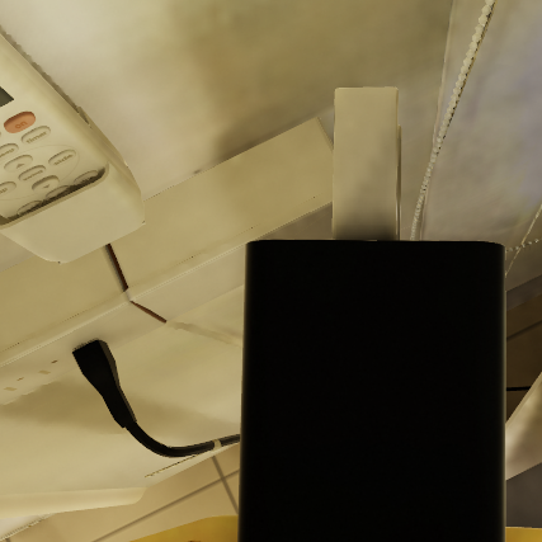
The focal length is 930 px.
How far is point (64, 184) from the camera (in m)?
0.35
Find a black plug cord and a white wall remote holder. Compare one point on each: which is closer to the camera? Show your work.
Black plug cord: pixel (99, 358), depth ≈ 47.1 cm
White wall remote holder: pixel (89, 206), depth ≈ 36.3 cm
Depths: 36.3 < 47.1
Closer: white wall remote holder
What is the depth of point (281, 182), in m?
0.45
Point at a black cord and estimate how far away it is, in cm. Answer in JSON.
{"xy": [144, 441], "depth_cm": 48.8}
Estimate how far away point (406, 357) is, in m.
0.08
